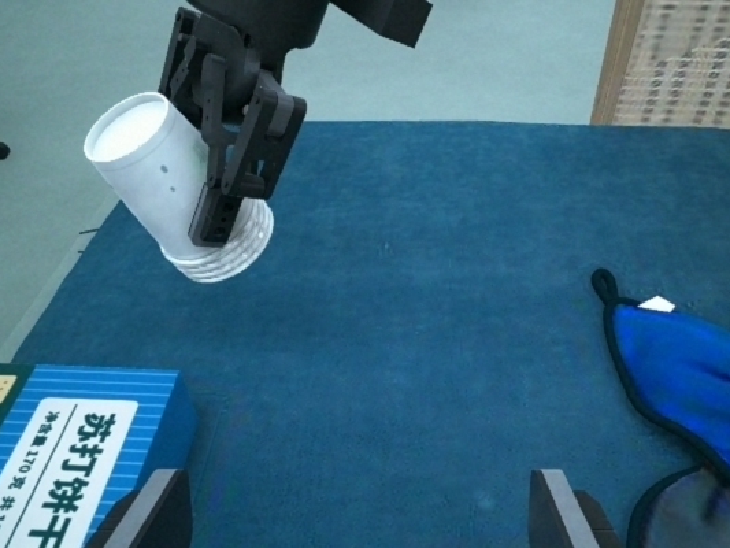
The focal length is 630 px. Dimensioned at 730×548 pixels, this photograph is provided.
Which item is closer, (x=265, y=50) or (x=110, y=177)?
(x=265, y=50)

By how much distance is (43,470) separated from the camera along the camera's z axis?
1.194 ft

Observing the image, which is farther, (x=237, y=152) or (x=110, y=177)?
(x=110, y=177)

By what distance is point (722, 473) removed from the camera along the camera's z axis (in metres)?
0.382

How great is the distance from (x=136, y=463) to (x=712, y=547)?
1.106ft

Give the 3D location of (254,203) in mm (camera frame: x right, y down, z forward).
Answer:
(-69, -44, 395)

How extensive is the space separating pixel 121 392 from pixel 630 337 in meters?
0.370

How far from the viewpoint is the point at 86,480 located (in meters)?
0.358

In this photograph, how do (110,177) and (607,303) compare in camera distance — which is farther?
(607,303)

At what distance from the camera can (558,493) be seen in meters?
0.141

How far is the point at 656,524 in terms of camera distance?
0.375 metres

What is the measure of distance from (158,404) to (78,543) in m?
0.088

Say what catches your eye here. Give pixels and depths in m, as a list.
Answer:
- paper cup (238, 250): 0.387 m

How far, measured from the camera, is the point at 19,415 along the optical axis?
39.3 cm

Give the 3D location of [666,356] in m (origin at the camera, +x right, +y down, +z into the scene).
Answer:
(0.222, 0.061, 0.455)

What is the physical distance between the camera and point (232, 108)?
335 millimetres

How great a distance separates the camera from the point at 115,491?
352 mm

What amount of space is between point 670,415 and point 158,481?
0.381 metres
